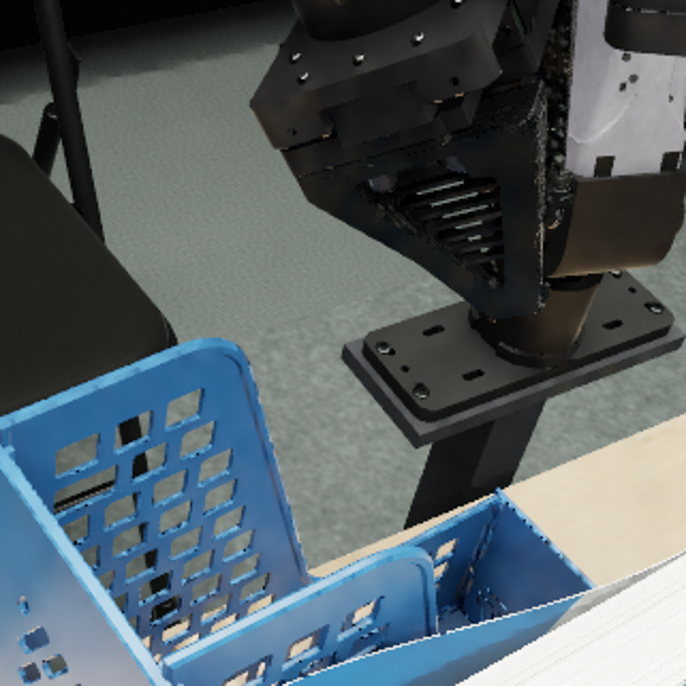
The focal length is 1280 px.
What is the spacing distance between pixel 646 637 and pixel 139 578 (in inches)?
6.48

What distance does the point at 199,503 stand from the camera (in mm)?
418

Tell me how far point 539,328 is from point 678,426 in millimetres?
104

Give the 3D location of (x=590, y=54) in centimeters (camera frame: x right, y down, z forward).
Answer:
(12.2, -14.3, 65.6)

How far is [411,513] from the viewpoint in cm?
92.9

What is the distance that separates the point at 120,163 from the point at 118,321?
34.50 inches

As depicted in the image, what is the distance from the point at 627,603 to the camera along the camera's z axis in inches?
14.48

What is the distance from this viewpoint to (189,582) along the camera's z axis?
0.45 metres

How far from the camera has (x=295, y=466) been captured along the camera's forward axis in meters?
1.47

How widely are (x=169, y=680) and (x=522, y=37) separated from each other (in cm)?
17.8

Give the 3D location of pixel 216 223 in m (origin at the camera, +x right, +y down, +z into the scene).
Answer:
(-0.174, -0.163, 1.752)

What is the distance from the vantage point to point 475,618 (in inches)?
25.05

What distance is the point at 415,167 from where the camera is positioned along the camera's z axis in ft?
1.14

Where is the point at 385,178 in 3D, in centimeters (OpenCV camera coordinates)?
(1.1, -4.3, 34.2)

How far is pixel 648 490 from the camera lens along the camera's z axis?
735mm

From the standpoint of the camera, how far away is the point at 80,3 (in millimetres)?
1771
